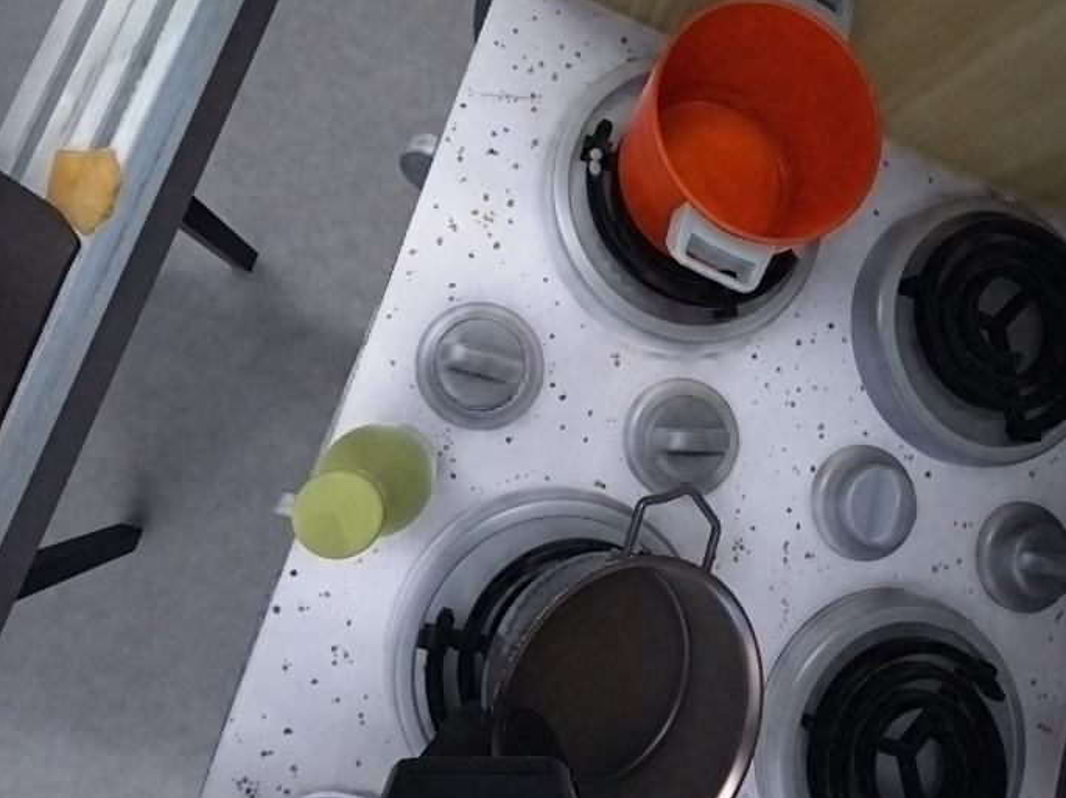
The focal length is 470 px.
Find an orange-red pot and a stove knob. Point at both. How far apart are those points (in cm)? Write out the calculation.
Orange-red pot: at (752, 153), depth ≈ 20.0 cm
Stove knob: at (476, 367), depth ≈ 17.9 cm
Offset across the image ≈ 14.8 cm
Depth offset = 20.0 − 17.9 = 2.1 cm
Straight-line distance = √(offset across the image² + depth offset²) = √(14.8² + 2.1²) = 14.9 cm
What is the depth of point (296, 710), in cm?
18.2
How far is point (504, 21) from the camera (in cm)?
20.9
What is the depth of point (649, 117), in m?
0.15
